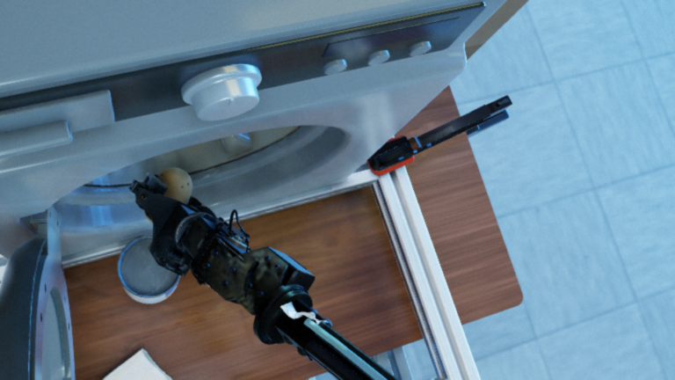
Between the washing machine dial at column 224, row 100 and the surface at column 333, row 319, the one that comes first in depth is the washing machine dial at column 224, row 100.
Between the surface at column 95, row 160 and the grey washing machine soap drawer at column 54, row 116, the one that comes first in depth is the grey washing machine soap drawer at column 54, row 116.
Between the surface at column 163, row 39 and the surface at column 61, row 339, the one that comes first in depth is the surface at column 163, row 39.
